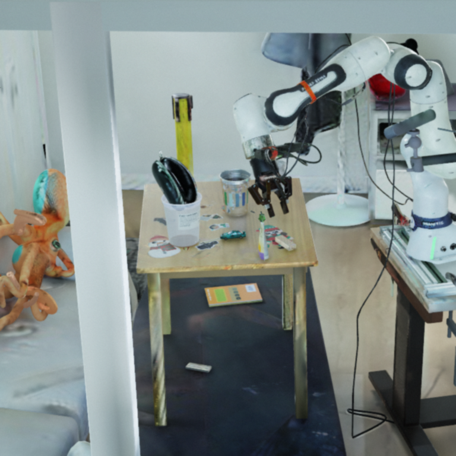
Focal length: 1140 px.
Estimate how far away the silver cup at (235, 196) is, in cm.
353.9
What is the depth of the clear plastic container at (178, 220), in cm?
335.1
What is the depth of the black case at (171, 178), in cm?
325.2
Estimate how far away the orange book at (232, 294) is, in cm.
413.0
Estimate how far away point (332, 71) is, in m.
3.21
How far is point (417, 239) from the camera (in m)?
3.60
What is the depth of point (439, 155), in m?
2.89
